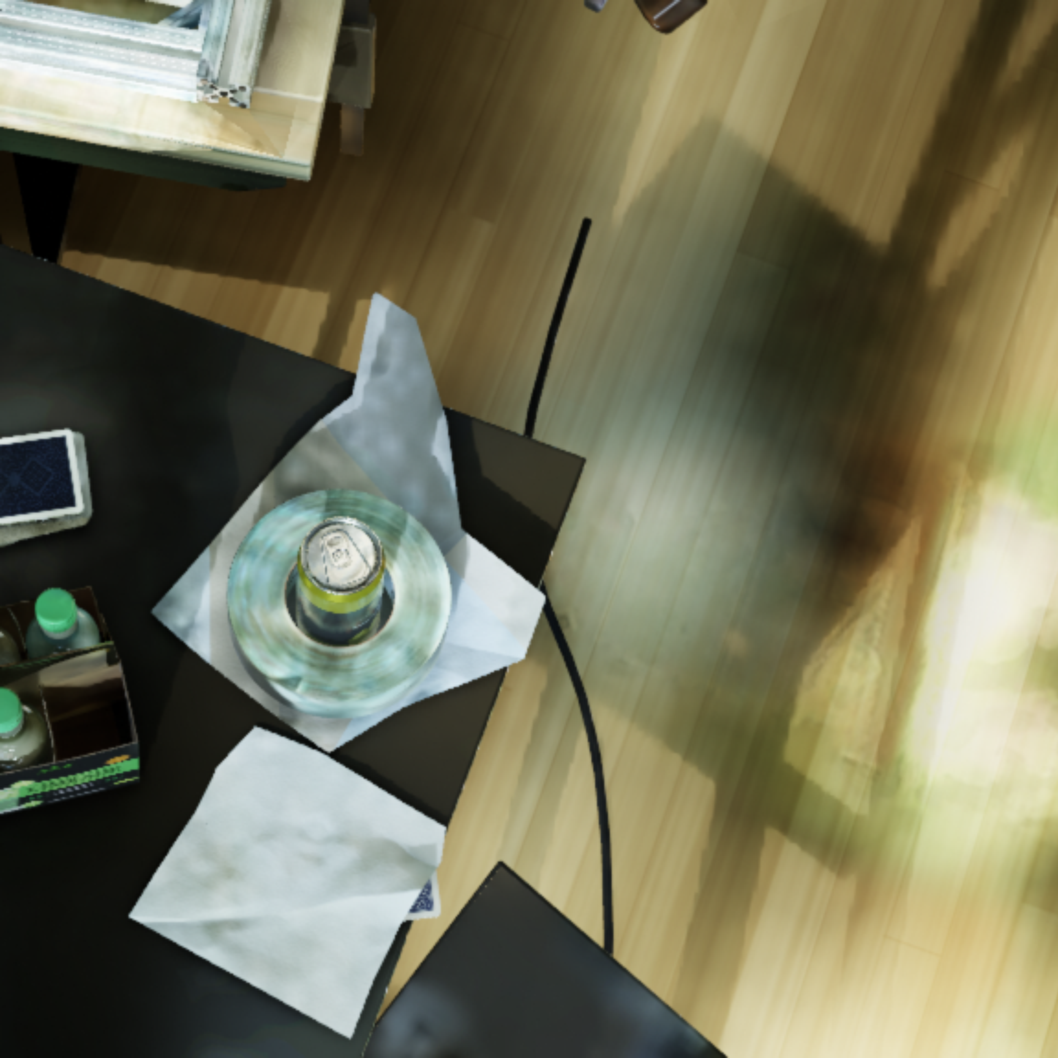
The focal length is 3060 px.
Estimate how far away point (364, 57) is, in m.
2.332
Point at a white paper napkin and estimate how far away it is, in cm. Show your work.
Position in the image: (333, 891)
Opposite edges: (192, 817), (398, 930)
Size in pixels = √((398 − 192)² + (930 − 817)²) = 235 px
Physical size ≈ 16.2 cm
Depth = focal length × physical size / size in pixels = 3060 × 16.2 / 235 = 210.9 cm
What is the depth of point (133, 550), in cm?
215.6
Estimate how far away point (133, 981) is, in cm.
206.1
